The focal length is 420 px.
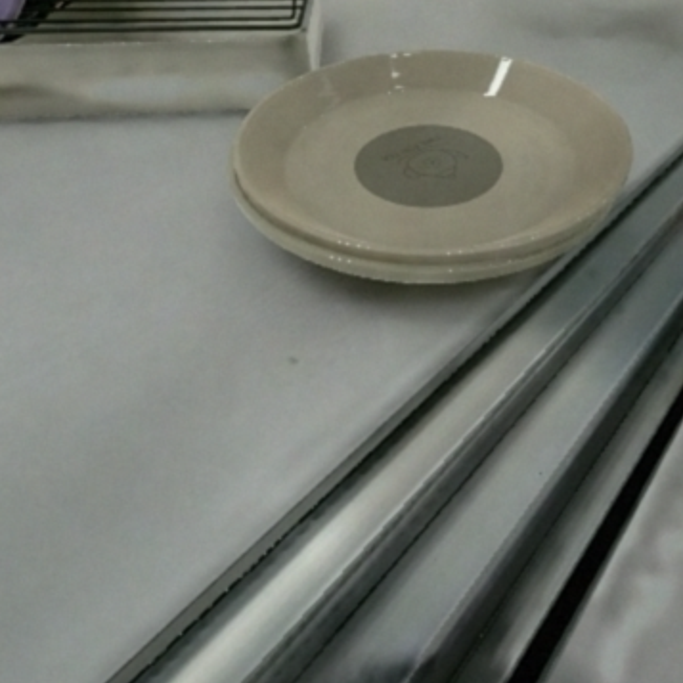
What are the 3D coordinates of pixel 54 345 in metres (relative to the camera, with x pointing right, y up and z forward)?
(-0.111, 0.004, 0.192)

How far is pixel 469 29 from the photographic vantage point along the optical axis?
388 mm

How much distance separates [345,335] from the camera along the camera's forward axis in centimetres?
17.6

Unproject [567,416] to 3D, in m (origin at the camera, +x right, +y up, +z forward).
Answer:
(0.091, -0.026, 0.155)

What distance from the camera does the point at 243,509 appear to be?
0.144 metres

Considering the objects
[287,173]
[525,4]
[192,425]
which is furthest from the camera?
[525,4]

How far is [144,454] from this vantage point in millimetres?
159

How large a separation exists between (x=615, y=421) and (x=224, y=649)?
0.502ft

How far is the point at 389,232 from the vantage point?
0.605 feet

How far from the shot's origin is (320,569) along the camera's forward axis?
0.464ft

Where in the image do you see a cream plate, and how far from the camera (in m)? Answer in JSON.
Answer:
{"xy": [387, 176], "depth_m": 0.214}

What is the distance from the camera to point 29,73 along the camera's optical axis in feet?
0.971

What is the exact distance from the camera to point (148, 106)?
31.0cm

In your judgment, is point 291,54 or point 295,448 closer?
point 295,448

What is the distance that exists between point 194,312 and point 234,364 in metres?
0.036

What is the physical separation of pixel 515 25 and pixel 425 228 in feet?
1.297

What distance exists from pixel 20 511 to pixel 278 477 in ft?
0.254

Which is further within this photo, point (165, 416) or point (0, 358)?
point (0, 358)
